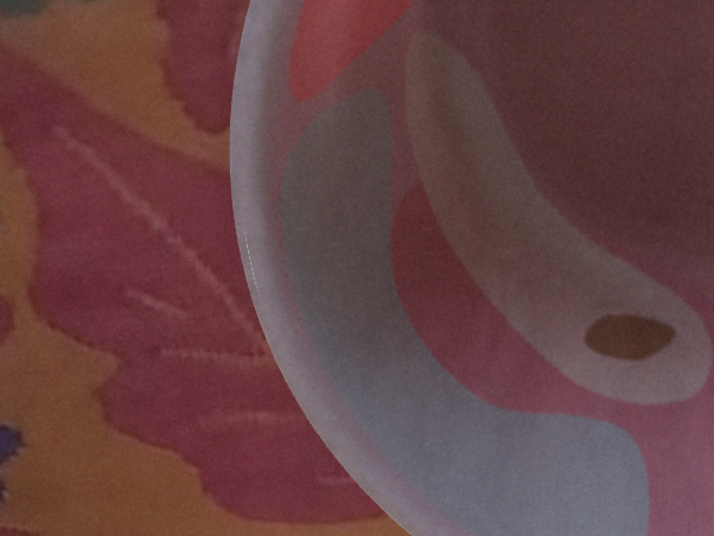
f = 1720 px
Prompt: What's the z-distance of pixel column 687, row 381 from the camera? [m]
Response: 0.270

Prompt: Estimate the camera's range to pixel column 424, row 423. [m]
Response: 0.236

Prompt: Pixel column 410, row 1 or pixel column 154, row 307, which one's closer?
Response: pixel column 410, row 1

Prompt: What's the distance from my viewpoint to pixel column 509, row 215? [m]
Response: 0.274

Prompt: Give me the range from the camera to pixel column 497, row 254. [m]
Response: 0.269

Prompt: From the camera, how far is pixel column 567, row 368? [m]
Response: 0.264

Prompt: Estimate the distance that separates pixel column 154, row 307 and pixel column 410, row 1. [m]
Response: 0.076

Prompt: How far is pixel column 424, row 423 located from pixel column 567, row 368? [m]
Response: 0.037

